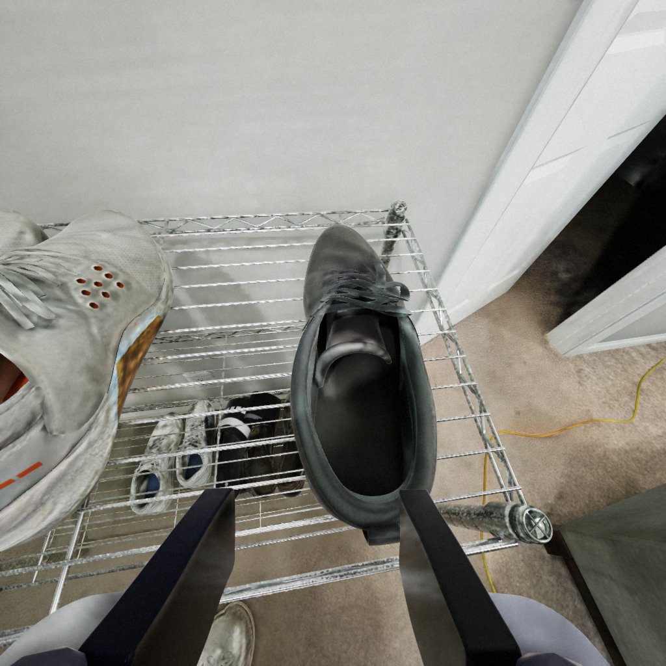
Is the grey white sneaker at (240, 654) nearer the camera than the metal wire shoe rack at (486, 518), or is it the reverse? That's the metal wire shoe rack.
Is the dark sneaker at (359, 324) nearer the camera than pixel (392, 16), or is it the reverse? That's the dark sneaker at (359, 324).
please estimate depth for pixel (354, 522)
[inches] The camera is 4.9 inches from pixel (354, 522).
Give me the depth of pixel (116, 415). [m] Around 0.216 meters.
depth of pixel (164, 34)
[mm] Maybe 262 millimeters.
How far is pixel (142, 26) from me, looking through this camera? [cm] Its depth is about 25.6 centimeters.
